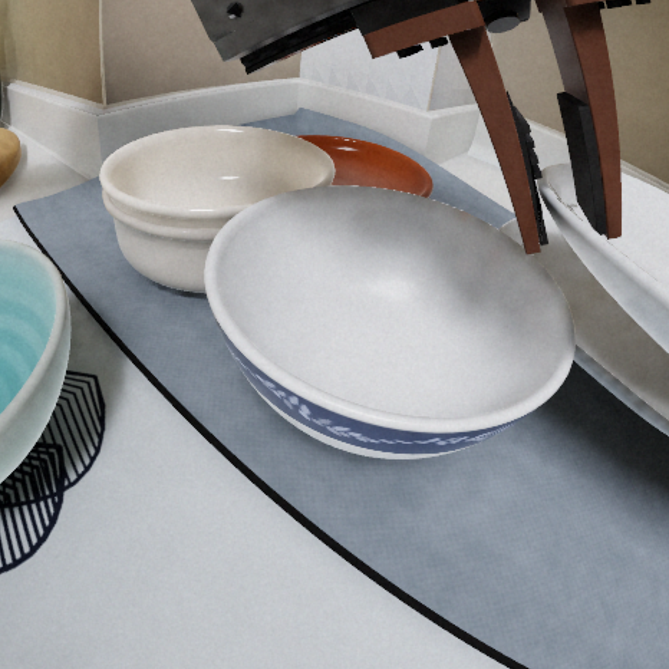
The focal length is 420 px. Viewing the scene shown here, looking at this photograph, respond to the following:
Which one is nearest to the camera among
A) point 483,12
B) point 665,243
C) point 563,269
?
point 483,12

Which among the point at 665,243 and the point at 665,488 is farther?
the point at 665,243

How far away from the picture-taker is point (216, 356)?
0.166 metres

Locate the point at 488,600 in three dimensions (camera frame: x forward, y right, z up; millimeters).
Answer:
(107, 48, -82)

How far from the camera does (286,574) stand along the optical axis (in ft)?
0.359

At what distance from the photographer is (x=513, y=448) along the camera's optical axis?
15.3 cm

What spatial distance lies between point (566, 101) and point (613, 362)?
15.4 centimetres

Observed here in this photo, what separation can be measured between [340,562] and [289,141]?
214 millimetres

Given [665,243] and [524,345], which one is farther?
[665,243]

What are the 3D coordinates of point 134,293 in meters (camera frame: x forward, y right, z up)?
(0.186, -0.096, 0.018)

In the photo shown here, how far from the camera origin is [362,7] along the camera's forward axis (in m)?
0.072

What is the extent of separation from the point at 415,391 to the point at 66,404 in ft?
0.433

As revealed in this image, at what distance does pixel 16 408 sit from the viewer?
8.1 centimetres

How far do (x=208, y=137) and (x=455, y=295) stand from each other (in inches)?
6.82

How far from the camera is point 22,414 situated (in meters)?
0.083

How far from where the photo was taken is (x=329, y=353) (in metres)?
0.163

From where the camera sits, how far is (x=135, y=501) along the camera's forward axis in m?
0.116
